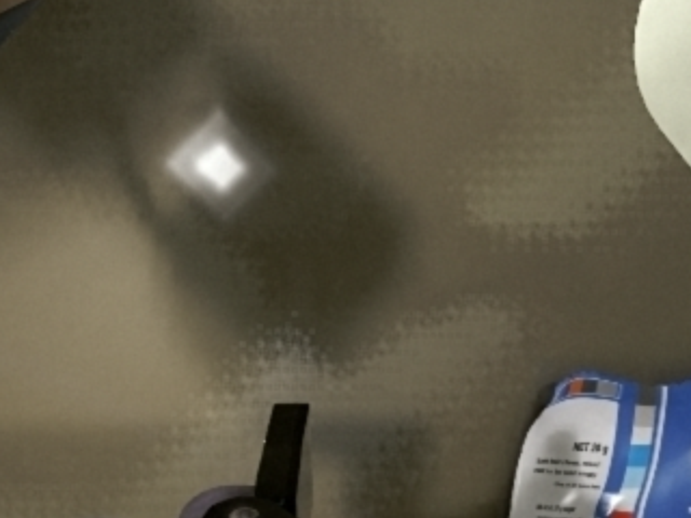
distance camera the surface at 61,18 Around 8.4 in.
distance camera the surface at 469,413 Around 9.1 in.
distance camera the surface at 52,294 Around 8.9 in.
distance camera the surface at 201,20 Around 8.3 in.
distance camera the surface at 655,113 Around 16.9 in.
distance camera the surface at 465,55 Around 8.4 in.
